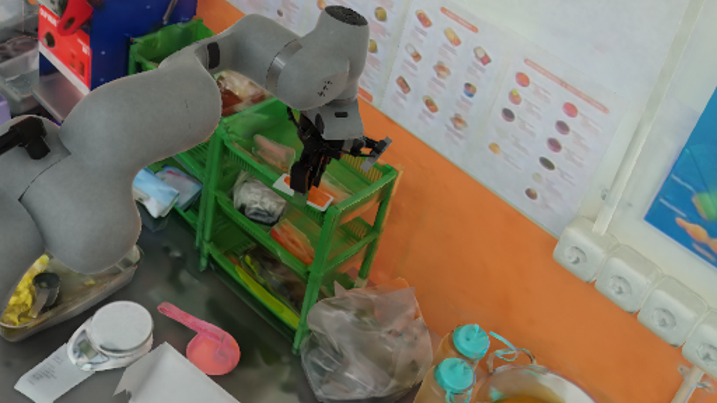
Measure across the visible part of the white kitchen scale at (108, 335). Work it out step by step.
Physical span ≈ 13.9 cm
Edge pixels: (73, 335), (152, 335)
Span in pixels = 152 − 73 = 79 px
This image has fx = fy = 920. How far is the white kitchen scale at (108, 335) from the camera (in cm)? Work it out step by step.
Distance from the camera = focal length × physical span / span in pixels = 920 × 13.9 / 79 = 161.9 cm
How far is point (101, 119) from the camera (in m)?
1.040
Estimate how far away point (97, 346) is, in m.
1.612
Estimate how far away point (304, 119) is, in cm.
143.9
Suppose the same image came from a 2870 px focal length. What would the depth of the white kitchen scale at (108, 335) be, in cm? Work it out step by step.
Distance from the camera = focal length × physical span / span in pixels = 2870 × 13.9 / 79 = 505.0 cm
